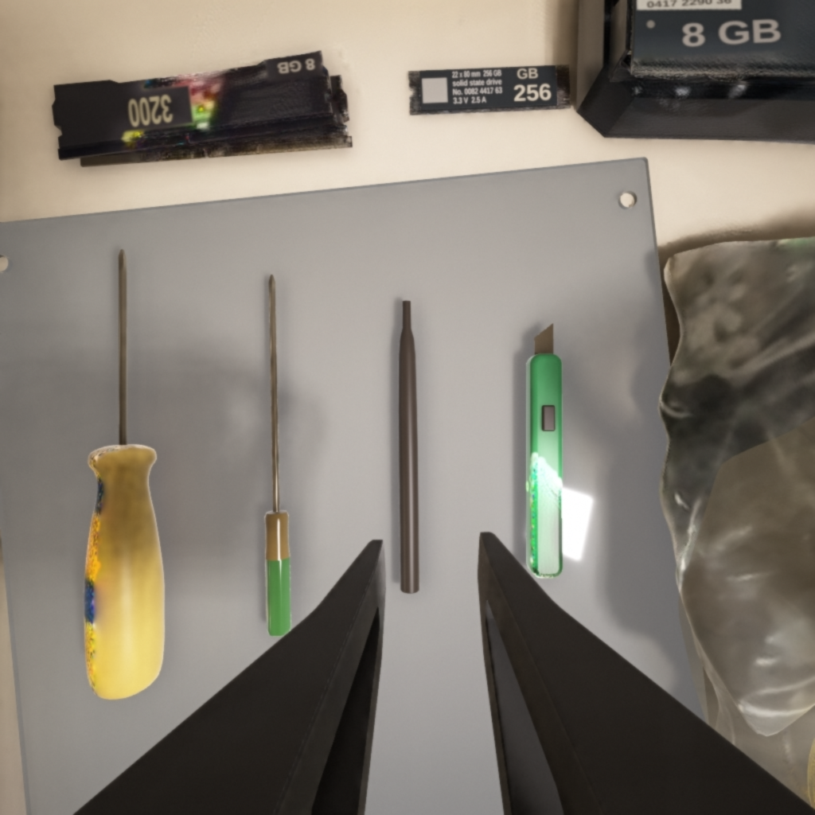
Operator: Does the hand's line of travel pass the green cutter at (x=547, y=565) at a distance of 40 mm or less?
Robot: Nope.
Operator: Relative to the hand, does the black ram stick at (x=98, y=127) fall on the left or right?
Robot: Left.
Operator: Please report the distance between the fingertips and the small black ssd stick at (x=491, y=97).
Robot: About 225 mm.
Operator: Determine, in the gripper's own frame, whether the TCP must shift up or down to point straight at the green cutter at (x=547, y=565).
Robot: Down.
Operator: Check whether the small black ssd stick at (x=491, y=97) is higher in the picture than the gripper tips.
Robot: Yep.
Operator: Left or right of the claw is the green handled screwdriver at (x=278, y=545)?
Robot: Left.
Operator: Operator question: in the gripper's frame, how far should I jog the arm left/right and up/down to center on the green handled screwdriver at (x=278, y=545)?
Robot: Left 69 mm / down 71 mm.
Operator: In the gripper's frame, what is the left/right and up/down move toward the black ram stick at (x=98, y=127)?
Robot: Left 157 mm / up 104 mm.
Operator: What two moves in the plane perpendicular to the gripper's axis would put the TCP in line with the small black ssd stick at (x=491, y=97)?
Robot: Right 28 mm / up 118 mm.
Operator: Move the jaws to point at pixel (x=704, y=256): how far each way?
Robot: Right 123 mm / up 50 mm.
